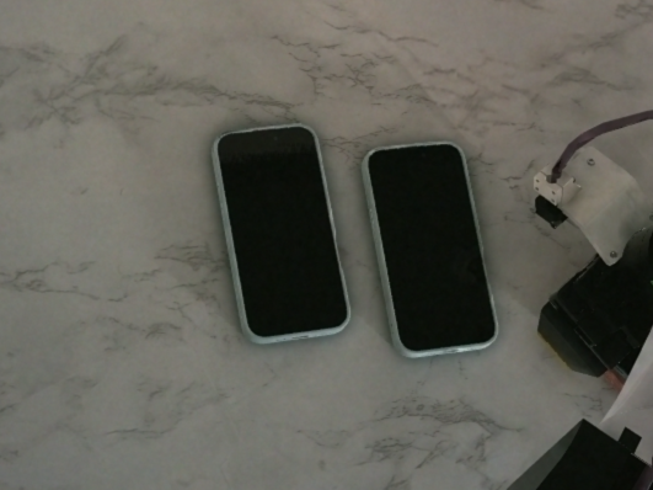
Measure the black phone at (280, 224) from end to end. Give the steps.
True span ≈ 14.5 cm
Endpoints: (264, 129), (299, 332)
Apparent span = √((299 − 264)² + (332 − 129)²) = 206 px
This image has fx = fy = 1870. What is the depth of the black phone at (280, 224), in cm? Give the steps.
Depth = focal length × true span ÷ apparent span = 1870 × 14.5 ÷ 206 = 131.6 cm
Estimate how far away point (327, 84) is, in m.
1.340
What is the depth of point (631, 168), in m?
1.373
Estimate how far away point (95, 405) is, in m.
1.222
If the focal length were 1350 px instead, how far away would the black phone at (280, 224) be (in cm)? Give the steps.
Depth = focal length × true span ÷ apparent span = 1350 × 14.5 ÷ 206 = 95.0 cm
